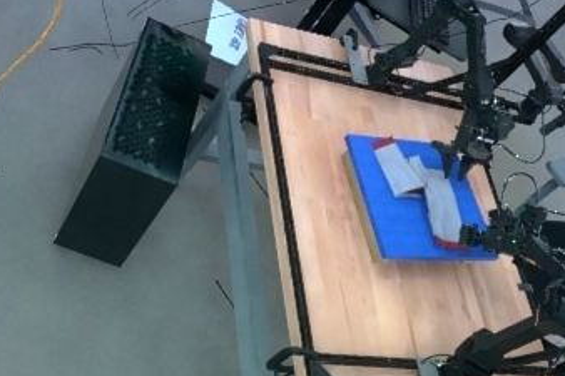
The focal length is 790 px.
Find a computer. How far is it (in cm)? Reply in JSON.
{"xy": [142, 154], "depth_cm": 223.3}
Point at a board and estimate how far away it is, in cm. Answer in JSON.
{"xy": [390, 219], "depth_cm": 199.1}
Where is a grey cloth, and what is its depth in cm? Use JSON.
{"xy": [447, 218], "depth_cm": 207.7}
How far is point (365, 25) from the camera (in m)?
3.761
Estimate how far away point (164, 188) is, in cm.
223.8
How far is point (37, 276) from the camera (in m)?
2.494
